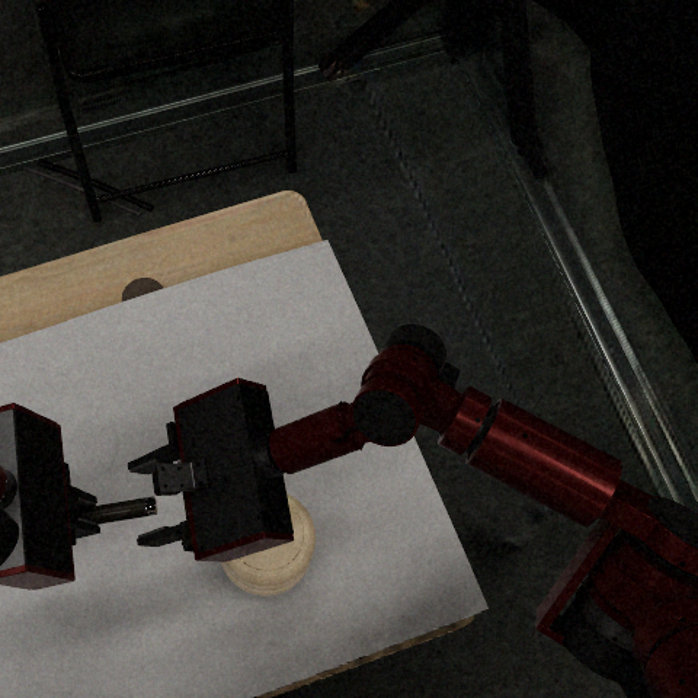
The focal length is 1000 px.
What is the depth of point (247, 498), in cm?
88.3
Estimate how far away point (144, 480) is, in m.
1.172
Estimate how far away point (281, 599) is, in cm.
111.8
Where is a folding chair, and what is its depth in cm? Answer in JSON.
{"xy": [221, 28], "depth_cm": 168.4}
